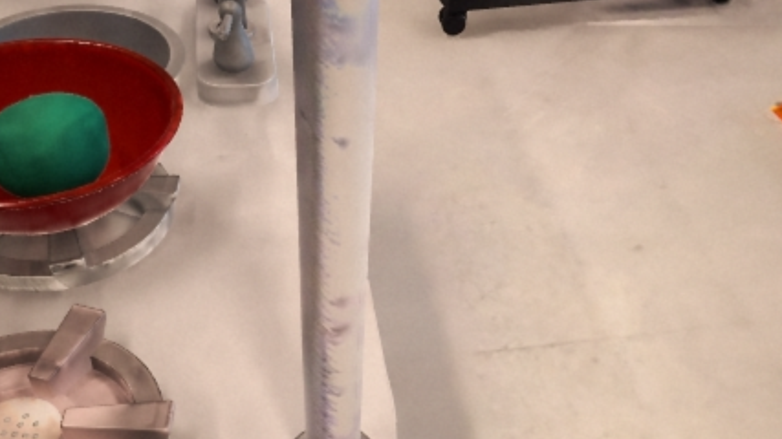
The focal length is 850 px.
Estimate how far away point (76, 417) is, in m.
0.387
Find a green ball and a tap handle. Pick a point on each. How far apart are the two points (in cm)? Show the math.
Green ball: at (13, 149), depth ≈ 44.5 cm
Tap handle: at (226, 46), depth ≈ 60.8 cm
Gap across the image ≈ 11.1 cm
Depth gap = 60.8 - 44.5 = 16.3 cm
Straight-line distance = √(gap across the image² + depth gap²) = √(11.1² + 16.3²) = 19.7 cm
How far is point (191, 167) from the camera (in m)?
0.566
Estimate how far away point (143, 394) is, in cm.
41.7
